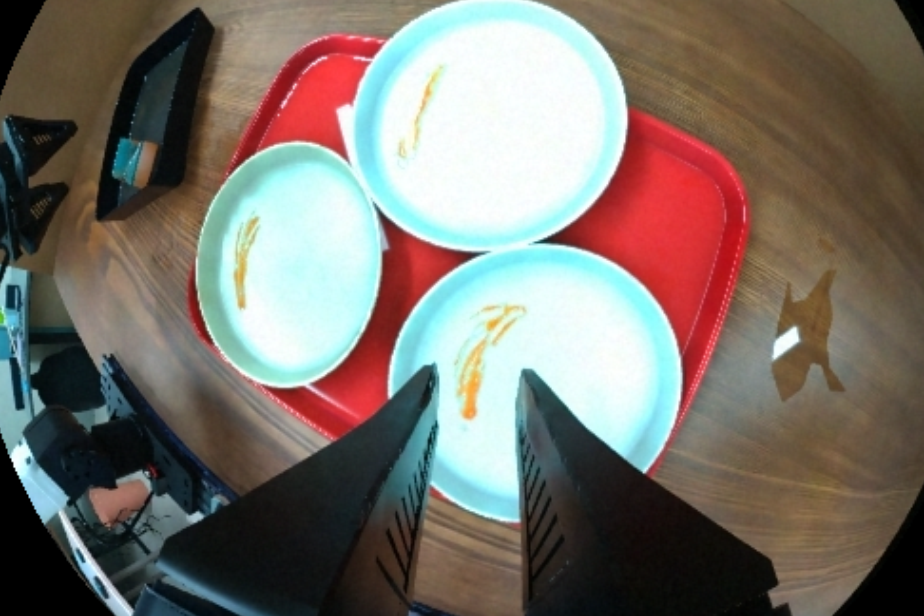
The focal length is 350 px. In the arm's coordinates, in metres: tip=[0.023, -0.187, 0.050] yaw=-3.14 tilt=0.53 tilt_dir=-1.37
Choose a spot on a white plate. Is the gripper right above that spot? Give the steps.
White plate: at (257, 248)
Going straight down, the gripper lands at: (501, 333)
Offset right in the image: about -0.199 m
Offset up in the image: about 0.047 m
Image right, in the arm's axes = (cos(yaw), sin(yaw)) = (cos(-3.14), sin(-3.14)) = (-1.000, -0.002)
Image up, in the arm's axes = (-sin(yaw), cos(yaw)) = (0.002, -1.000)
Move = offset right * image right + offset up * image up = -0.199 * (-1.000, -0.002) + 0.047 * (0.002, -1.000) = (0.199, -0.047) m
Goal = tip + move = (0.023, -0.187) + (0.199, -0.047) = (0.222, -0.234) m
Distance to move = sqrt(0.199^2 + (-0.047)^2) = 0.204 m
Lined up (within 0.02 m)? 0.204 >= 0.02, so no
